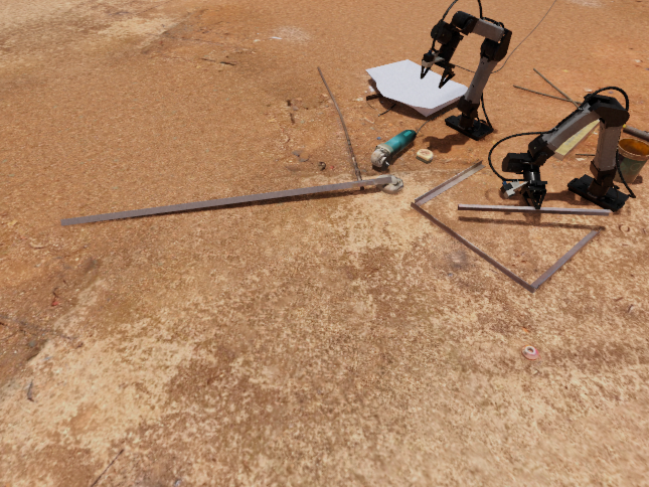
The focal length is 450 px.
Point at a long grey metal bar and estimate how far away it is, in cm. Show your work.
Position in the image: (246, 199)
Endpoints: (61, 222), (391, 179)
Apparent size = √((391 − 61)² + (222 − 179)²) = 333 px
Real size ≈ 124.6 cm
Depth = focal length × real size / apparent size = 450 × 124.6 / 333 = 168.4 cm
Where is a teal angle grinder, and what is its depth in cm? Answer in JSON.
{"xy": [390, 147], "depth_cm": 189.6}
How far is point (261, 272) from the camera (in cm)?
149.0
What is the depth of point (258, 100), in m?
2.34
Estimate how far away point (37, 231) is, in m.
1.62
